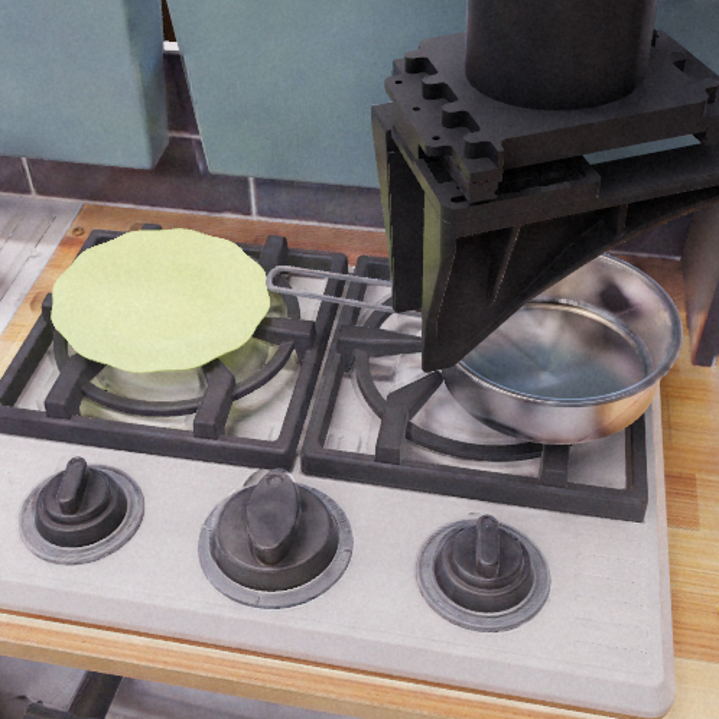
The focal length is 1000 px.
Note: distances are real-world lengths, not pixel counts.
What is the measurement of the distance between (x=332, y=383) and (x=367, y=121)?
0.125 meters

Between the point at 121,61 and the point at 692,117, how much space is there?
0.265 metres

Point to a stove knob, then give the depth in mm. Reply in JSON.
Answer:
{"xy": [493, 563], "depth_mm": 346}

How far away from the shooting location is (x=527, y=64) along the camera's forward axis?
29.9 cm

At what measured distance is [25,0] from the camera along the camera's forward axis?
440 millimetres

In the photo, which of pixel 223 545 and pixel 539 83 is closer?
pixel 539 83

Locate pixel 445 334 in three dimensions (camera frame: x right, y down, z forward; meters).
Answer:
(0.030, -0.009, 0.358)

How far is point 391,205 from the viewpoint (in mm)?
368

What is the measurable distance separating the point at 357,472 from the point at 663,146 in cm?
20.0

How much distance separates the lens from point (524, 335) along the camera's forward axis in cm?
43.5

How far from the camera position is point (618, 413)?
379mm

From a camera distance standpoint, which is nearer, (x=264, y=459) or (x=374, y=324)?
(x=264, y=459)

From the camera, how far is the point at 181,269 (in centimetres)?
47.0

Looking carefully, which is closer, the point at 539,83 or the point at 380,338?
the point at 539,83

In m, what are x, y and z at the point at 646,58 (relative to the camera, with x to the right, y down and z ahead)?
(0.087, -0.091, 0.311)

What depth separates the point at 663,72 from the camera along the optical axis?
32.0cm

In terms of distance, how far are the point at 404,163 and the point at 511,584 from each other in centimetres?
15.4

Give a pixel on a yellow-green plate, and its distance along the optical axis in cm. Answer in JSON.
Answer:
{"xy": [130, 319], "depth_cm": 44.4}

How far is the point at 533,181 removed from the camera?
1.013 feet
